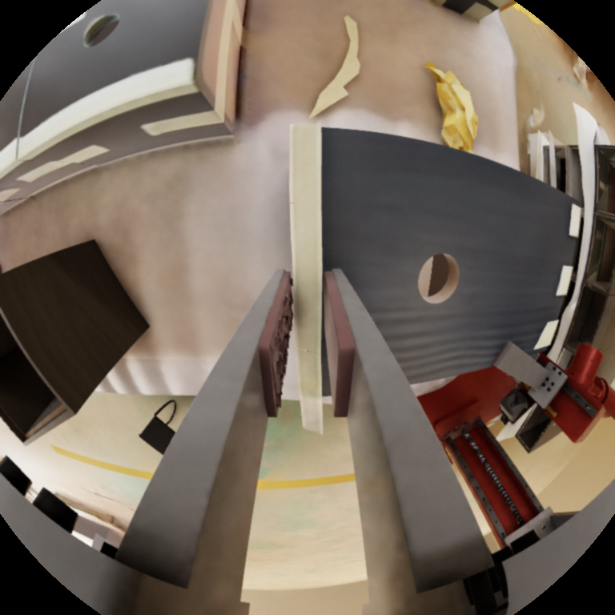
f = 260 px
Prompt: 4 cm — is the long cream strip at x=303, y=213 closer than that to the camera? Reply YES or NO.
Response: NO.

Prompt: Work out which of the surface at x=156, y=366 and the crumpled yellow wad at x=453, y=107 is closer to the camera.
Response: The crumpled yellow wad at x=453, y=107.

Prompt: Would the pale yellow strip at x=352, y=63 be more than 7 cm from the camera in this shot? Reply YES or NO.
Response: YES.

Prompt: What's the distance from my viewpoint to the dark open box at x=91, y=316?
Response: 15.7 cm.

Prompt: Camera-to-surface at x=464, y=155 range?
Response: 9.2 cm.

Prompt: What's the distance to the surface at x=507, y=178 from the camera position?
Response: 9.7 cm.

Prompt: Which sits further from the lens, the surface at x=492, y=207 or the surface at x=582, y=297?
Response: The surface at x=582, y=297.

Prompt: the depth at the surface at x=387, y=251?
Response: 10.8 cm.

